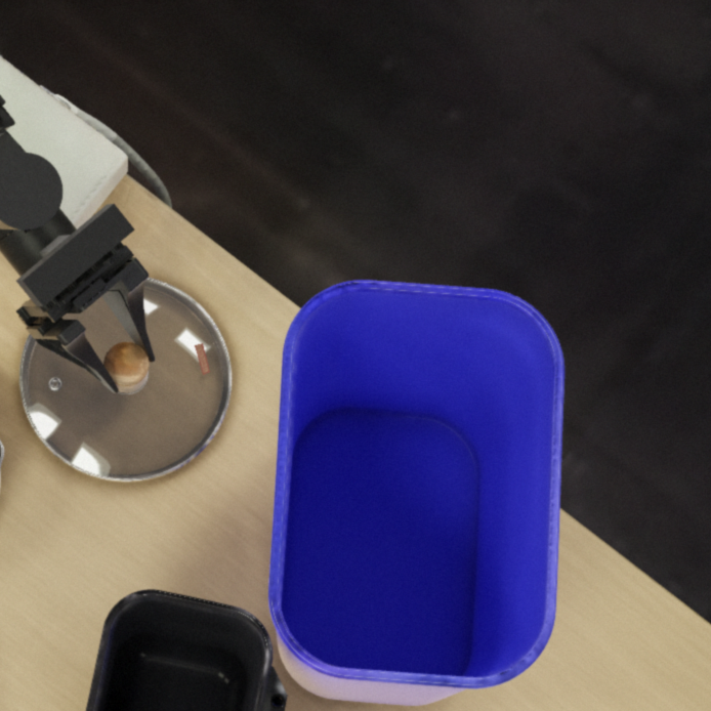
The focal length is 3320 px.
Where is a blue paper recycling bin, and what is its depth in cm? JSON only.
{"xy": [451, 381], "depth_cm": 257.9}
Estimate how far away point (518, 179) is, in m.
3.495
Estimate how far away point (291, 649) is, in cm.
232.6
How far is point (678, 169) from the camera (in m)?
3.505
